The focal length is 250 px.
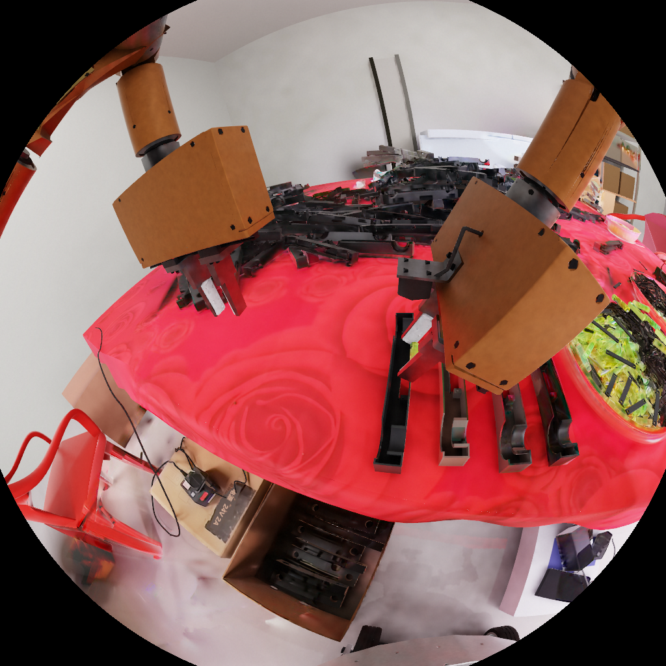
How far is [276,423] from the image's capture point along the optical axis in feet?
0.85

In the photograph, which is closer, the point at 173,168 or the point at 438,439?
the point at 173,168

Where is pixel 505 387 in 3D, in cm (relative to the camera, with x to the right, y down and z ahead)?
(9.5, 3.0, 11.2)

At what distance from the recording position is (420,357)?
0.600ft

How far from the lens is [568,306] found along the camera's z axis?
0.07 meters

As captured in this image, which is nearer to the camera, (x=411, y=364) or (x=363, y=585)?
(x=411, y=364)

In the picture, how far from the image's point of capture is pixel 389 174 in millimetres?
956

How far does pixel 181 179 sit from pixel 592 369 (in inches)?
18.10

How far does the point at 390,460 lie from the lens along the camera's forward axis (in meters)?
0.20

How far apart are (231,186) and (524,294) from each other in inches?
6.69

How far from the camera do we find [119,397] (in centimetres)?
84.5

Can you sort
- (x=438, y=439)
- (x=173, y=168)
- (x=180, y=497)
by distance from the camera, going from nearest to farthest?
(x=173, y=168) → (x=438, y=439) → (x=180, y=497)

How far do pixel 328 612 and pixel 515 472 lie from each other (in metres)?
0.63

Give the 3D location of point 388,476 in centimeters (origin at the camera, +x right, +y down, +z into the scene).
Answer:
(5.0, 12.8, 19.2)

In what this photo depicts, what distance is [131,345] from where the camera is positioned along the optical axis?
0.49 meters

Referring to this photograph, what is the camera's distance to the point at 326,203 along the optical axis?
0.81 meters

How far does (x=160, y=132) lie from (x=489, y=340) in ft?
0.84

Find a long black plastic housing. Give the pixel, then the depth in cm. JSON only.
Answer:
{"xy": [390, 423], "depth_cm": 23.0}
